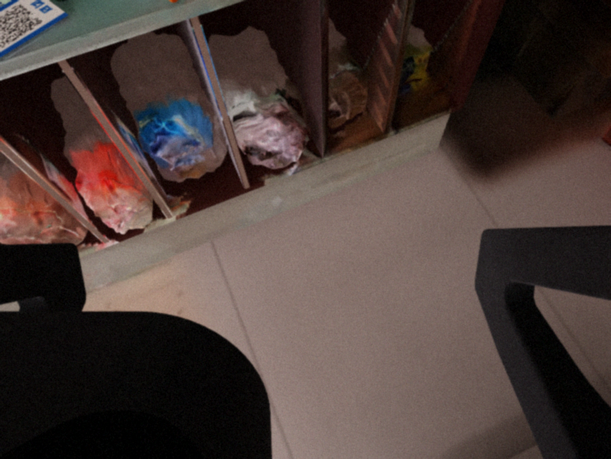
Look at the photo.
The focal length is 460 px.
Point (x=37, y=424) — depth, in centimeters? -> 1.5
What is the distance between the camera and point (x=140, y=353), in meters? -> 0.019
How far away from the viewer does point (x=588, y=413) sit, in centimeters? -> 7.2
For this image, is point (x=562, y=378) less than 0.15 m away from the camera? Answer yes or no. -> yes
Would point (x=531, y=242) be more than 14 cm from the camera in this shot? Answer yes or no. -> no
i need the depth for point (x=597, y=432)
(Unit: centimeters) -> 7.0
